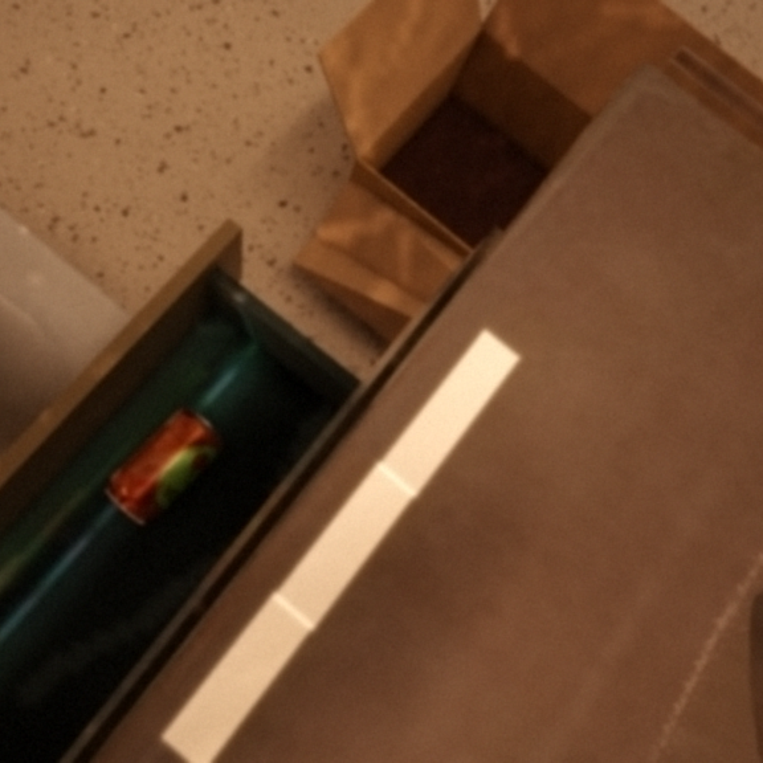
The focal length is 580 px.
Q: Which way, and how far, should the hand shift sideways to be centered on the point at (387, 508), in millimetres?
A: For the point at (387, 508): 17 mm right.
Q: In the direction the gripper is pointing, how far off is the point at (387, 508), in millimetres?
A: Around 68 mm forward.
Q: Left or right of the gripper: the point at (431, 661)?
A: Confirmed: right.
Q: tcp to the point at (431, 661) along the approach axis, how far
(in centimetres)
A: Around 6.3 cm forward.
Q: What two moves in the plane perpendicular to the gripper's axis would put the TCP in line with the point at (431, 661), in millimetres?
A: The sideways and vertical offset from the gripper's axis to the point at (431, 661) is 28 mm right and 30 mm down.
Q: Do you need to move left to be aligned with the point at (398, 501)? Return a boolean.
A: false
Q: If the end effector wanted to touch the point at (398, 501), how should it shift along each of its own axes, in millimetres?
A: You'd move 20 mm right, 11 mm up and 69 mm forward.
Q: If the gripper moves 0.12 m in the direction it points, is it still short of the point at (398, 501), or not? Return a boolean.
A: false
